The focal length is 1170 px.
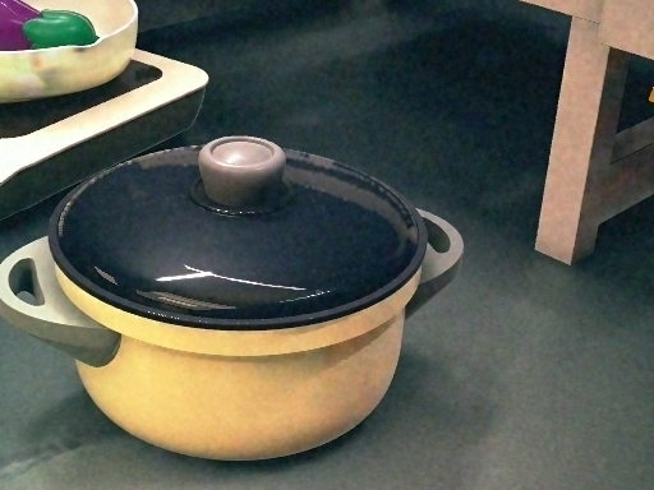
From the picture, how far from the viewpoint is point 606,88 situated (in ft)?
1.466

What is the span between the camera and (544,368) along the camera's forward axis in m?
0.415

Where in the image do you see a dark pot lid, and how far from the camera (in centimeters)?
(321,223), 35.2 centimeters

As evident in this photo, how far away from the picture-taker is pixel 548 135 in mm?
605

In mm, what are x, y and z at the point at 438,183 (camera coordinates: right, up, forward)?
(52, 29, 547)

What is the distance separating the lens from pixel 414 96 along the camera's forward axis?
0.644 meters

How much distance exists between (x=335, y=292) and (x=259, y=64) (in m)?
0.367

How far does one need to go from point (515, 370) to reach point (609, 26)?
12.6 cm

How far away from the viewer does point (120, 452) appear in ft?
1.184

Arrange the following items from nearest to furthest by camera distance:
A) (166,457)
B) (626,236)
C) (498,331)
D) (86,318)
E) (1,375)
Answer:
(86,318) → (166,457) → (1,375) → (498,331) → (626,236)

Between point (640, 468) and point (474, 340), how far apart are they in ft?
0.274

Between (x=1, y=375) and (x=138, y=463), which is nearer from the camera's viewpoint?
(x=138, y=463)

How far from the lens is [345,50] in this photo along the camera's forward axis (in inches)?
27.75

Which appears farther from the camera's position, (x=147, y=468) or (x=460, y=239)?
(x=460, y=239)

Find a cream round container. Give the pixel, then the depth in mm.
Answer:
[299, 410], 343 mm

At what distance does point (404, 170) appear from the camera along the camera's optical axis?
55.7cm

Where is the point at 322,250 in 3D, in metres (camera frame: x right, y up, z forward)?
(-0.001, -0.002, 0.341)

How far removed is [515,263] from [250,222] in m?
0.168

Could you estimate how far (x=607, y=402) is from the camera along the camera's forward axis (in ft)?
1.309
